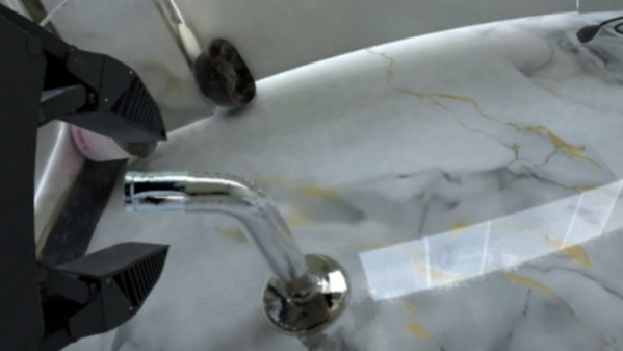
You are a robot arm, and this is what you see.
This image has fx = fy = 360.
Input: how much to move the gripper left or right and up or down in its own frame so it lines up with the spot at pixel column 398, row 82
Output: You'd move 18.9 cm right and 14.4 cm up.
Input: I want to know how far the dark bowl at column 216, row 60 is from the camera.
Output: I'd say 49.3 cm.
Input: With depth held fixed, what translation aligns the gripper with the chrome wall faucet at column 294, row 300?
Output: 7.0 cm right and 8.1 cm down, roughly.
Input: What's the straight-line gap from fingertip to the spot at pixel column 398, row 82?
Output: Around 36.8 cm, I'd say.
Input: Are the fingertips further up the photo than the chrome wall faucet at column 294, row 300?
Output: Yes.
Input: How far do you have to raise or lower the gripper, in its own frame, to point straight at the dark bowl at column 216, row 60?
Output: About 19.7 cm up.
